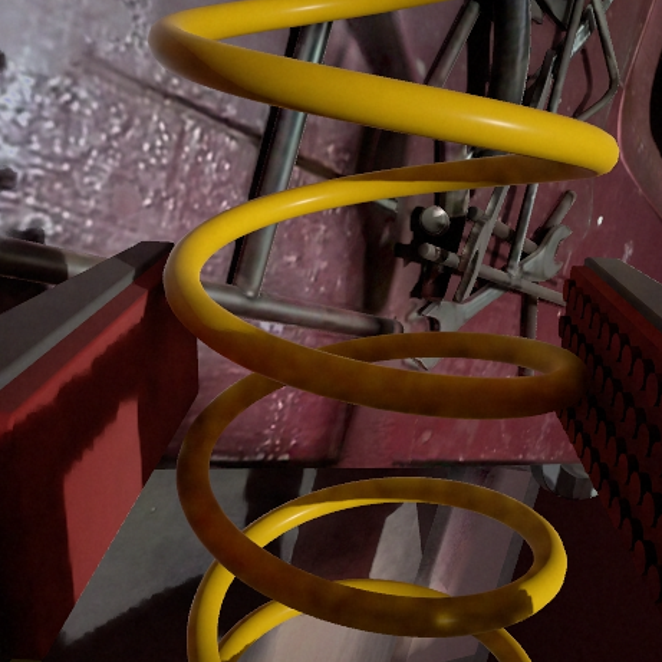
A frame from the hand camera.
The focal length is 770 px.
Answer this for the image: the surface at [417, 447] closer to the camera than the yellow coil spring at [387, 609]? no
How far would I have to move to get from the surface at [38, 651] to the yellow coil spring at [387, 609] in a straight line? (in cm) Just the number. 3.5
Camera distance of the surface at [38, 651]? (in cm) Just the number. 6.0
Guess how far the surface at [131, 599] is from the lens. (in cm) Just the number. 161.8
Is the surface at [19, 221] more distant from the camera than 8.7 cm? yes
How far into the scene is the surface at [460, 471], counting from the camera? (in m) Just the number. 1.337
